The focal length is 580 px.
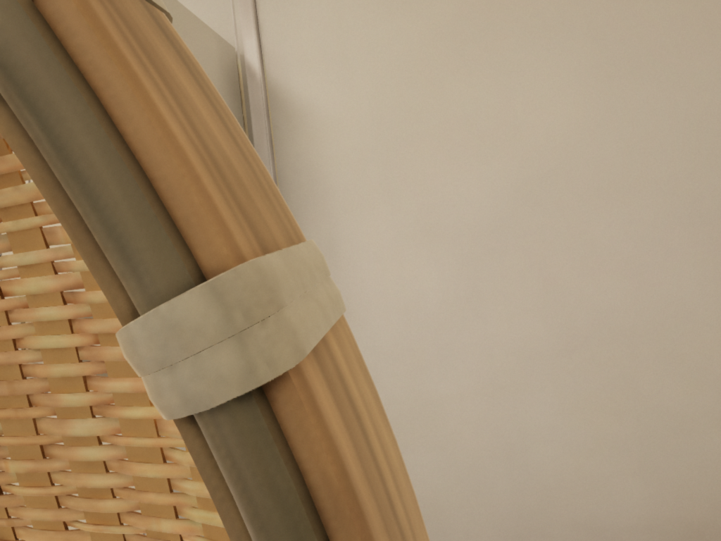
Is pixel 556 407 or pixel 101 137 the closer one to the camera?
pixel 101 137

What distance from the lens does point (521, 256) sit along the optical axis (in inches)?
58.56

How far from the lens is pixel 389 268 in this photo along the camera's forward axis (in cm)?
160.8

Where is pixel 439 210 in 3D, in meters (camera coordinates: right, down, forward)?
(0.217, -0.165, 1.581)

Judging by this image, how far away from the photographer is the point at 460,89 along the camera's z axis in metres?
1.609

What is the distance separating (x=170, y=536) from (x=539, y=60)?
5.339 ft

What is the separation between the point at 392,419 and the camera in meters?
1.546

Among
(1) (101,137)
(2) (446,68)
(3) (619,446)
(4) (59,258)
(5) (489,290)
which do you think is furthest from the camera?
(2) (446,68)

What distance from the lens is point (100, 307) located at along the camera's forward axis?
0.126 meters

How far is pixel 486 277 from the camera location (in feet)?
4.960

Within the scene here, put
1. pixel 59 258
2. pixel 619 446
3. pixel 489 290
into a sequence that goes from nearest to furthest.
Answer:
pixel 59 258 → pixel 619 446 → pixel 489 290

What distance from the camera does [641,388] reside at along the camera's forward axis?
135.0cm

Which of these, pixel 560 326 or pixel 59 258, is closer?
pixel 59 258

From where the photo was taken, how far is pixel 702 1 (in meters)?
1.421

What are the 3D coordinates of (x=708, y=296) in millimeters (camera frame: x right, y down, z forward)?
(801, 59, 1328)

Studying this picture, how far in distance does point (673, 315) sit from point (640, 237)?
200 mm

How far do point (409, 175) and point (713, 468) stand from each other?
1.016 metres

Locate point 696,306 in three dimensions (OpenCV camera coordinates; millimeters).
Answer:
(777, 82, 1334)

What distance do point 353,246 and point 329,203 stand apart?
0.155 m

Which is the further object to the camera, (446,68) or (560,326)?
(446,68)

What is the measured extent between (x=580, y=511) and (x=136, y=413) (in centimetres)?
145.7

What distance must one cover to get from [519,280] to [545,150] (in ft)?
1.140

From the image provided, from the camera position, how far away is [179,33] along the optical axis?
1.598 metres
